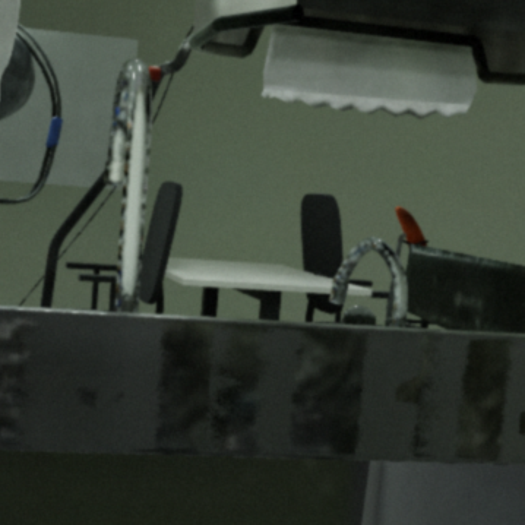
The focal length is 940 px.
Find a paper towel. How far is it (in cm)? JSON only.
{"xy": [364, 73], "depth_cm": 83.8}
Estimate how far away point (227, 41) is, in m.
0.85
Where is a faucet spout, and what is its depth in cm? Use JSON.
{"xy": [119, 168], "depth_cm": 85.9}
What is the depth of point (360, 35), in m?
0.84
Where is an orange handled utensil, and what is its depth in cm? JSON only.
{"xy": [416, 237], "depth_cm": 116.2}
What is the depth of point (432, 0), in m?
0.79
